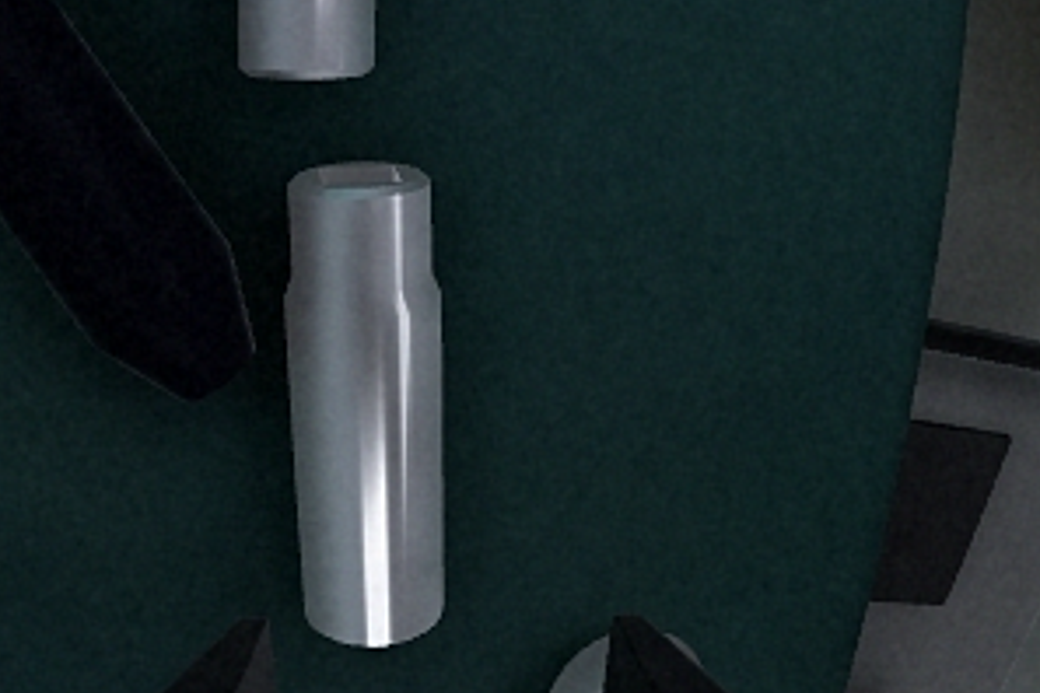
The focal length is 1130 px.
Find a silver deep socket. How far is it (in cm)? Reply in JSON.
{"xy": [355, 530], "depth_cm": 14.8}
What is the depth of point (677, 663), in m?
0.094
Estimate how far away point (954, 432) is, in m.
0.755
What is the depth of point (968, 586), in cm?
81.8
